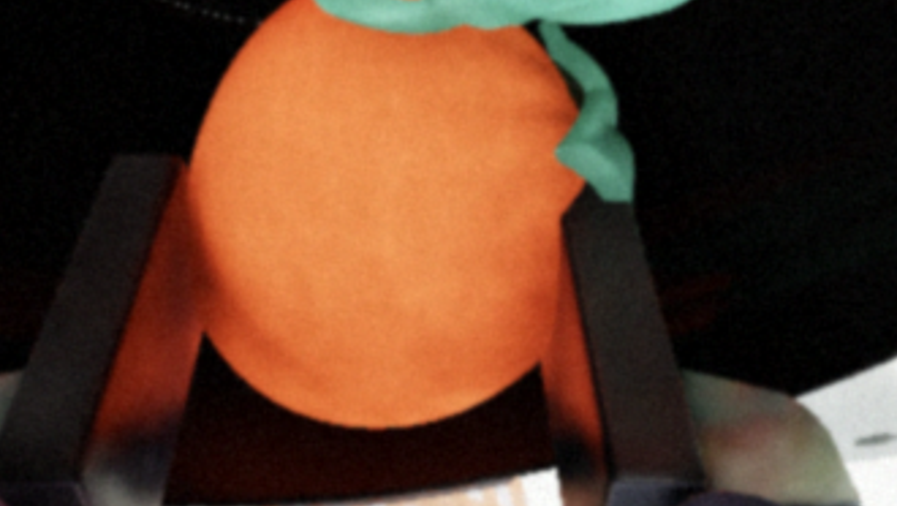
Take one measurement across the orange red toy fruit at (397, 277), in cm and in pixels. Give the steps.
Real span ≈ 4.0 cm
Opposite edges: (379, 426), (429, 32)
Span in pixels = √((429 - 379)² + (426 - 32)²) = 397 px
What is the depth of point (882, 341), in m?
0.089
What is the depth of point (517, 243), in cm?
7.9
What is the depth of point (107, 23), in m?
0.130
